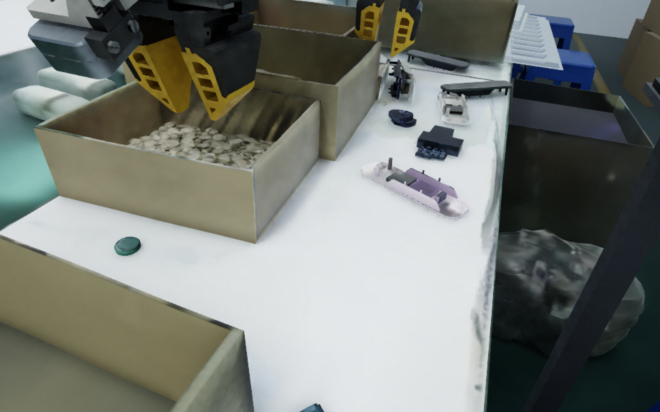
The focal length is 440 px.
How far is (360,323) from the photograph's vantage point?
0.25 metres

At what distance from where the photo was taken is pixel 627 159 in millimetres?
1315

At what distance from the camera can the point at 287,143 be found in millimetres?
320

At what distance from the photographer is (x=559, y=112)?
5.514 feet

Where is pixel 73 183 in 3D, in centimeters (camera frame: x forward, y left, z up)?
(32.8, 18.8, 1.7)

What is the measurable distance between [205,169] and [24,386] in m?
0.14

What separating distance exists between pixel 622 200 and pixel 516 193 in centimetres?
31.4

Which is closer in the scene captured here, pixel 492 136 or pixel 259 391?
pixel 259 391

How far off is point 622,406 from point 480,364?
1151mm

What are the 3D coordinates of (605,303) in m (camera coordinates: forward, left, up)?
(0.695, -0.442, -0.156)

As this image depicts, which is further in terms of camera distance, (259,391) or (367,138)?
(367,138)

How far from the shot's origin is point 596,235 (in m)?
1.47

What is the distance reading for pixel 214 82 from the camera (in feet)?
0.98

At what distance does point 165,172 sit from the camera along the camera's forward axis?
0.29 metres

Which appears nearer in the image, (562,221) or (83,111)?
(83,111)

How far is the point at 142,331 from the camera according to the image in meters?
0.18

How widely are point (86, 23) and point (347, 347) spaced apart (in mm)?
214

